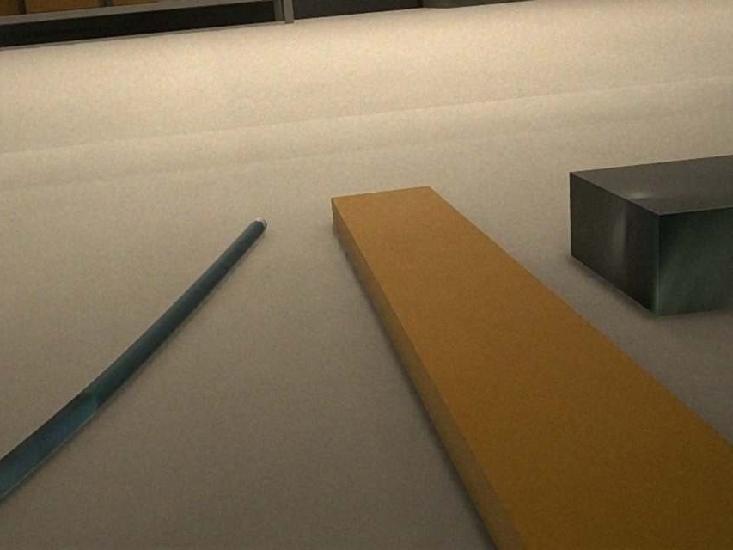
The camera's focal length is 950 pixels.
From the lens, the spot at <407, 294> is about 27.2 centimeters away.
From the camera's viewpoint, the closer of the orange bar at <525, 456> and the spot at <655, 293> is the orange bar at <525, 456>.
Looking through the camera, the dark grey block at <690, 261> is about 26.8 centimeters away.
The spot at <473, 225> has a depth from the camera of 34.1 centimeters.
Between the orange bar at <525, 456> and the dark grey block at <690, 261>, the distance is 11.7 centimeters.
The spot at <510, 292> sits 26.6 centimeters from the camera.
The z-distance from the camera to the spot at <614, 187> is 30.0 centimeters.
